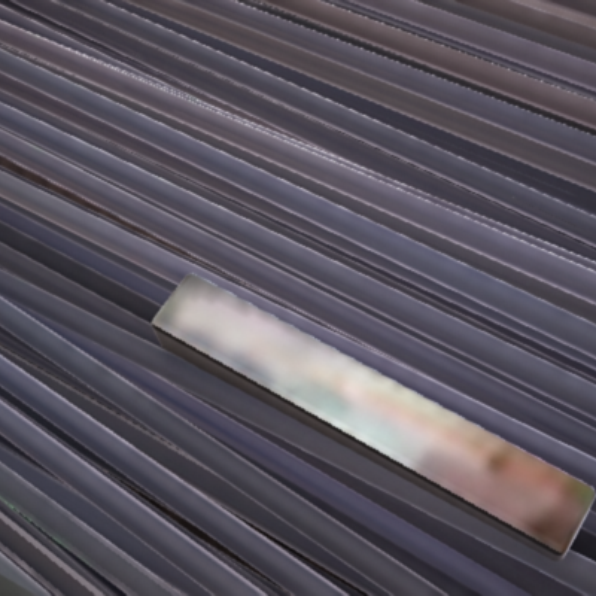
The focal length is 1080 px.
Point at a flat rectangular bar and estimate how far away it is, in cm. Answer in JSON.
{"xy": [471, 483], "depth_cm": 36.5}
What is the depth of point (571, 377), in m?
0.383
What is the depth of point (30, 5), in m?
0.525
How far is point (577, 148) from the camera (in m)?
0.445
